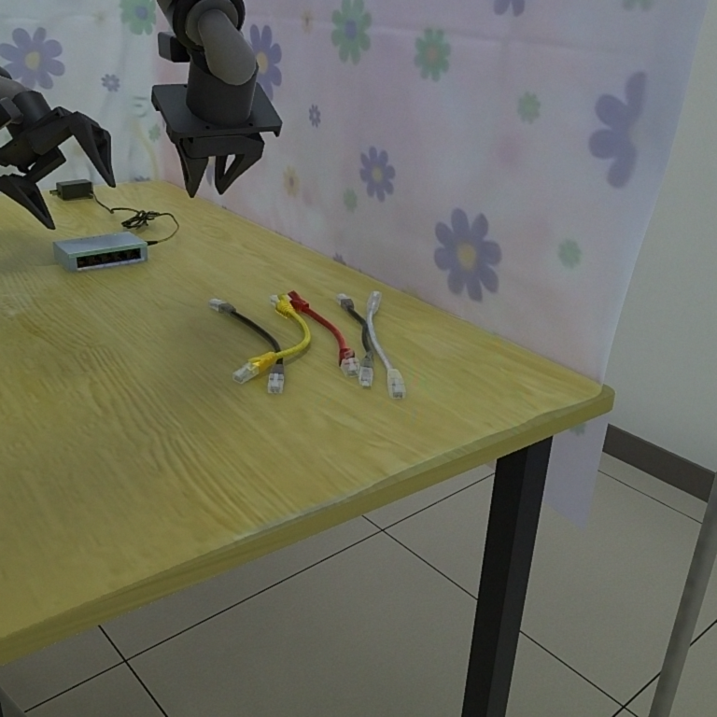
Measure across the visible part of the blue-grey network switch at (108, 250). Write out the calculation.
True size ≈ 11.2 cm
Edge pixels: (54, 258), (146, 245)
Size in the image = sqrt((146 - 54)^2 + (258 - 245)^2) = 93 px
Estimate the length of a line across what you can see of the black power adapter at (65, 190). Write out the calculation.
True size ≈ 6.8 cm
Edge pixels: (49, 192), (93, 188)
Size in the image = sqrt((93 - 49)^2 + (192 - 188)^2) = 44 px
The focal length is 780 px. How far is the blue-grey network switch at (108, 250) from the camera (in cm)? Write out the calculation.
Depth = focal length * true size / size in the image = 780 * 11.2 / 93 = 93.9 cm
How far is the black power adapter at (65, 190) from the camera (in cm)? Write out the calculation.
Depth = focal length * true size / size in the image = 780 * 6.8 / 44 = 120.5 cm
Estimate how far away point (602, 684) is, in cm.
134.8
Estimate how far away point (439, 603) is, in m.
1.512
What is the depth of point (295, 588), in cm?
153.3
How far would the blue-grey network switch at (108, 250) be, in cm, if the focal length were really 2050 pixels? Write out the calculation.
Depth = focal length * true size / size in the image = 2050 * 11.2 / 93 = 246.9 cm
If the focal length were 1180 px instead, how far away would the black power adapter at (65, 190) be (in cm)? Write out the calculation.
Depth = focal length * true size / size in the image = 1180 * 6.8 / 44 = 182.4 cm
